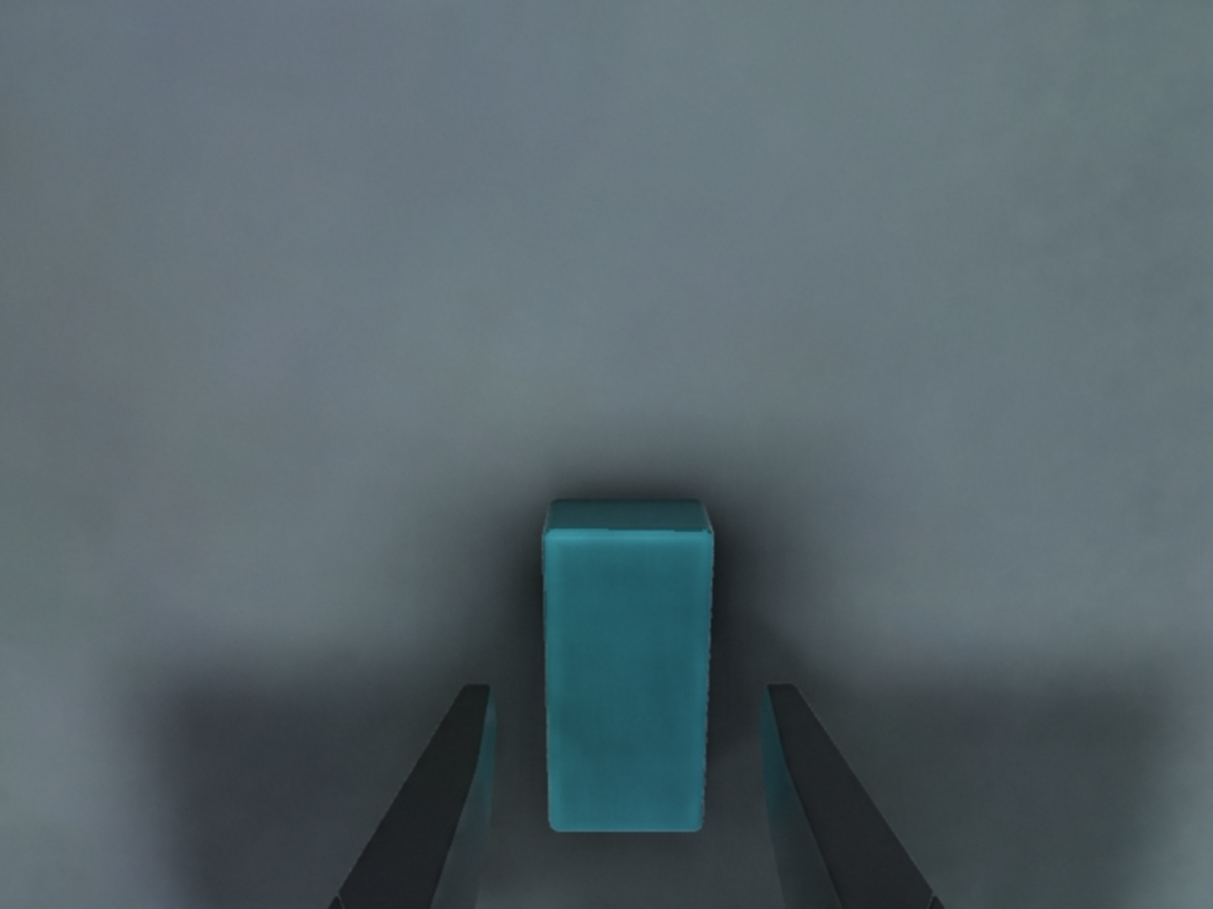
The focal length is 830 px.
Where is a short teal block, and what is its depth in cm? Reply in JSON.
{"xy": [616, 613], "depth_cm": 13.0}
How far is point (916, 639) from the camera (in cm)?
14.8
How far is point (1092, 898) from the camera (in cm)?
16.4
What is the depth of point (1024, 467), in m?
0.139
